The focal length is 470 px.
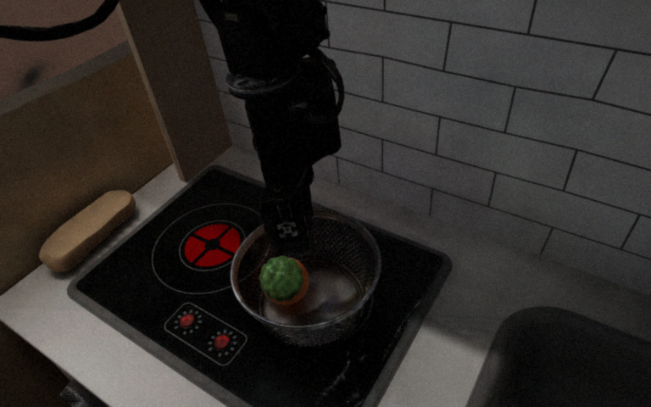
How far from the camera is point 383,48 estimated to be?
1.159 feet

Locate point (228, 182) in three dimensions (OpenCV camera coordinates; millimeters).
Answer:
(-101, -22, 488)

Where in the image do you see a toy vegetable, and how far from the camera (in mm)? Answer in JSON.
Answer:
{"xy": [281, 270], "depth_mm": 332}

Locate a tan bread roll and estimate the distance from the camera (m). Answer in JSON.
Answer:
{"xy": [110, 206], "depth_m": 0.445}

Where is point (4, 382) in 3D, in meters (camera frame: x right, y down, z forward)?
(-0.304, 0.170, 0.444)

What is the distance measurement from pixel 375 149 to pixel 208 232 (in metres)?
0.173

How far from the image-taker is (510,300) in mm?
366

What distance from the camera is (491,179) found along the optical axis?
0.374 metres

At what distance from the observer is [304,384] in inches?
12.79

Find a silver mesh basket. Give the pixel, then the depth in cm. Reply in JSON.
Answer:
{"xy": [329, 301], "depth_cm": 37.0}

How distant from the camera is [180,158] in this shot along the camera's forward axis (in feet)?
1.581

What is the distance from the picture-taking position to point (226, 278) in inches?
15.64

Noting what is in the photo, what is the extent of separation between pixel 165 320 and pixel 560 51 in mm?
338

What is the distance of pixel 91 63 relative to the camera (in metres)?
0.430

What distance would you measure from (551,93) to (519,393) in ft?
0.762

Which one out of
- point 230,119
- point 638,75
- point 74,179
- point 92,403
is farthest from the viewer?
point 230,119

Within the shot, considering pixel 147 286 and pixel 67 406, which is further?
pixel 67 406

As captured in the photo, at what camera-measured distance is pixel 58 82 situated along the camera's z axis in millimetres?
403

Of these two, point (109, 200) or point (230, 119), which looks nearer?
point (109, 200)

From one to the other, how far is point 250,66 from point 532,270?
28.6cm
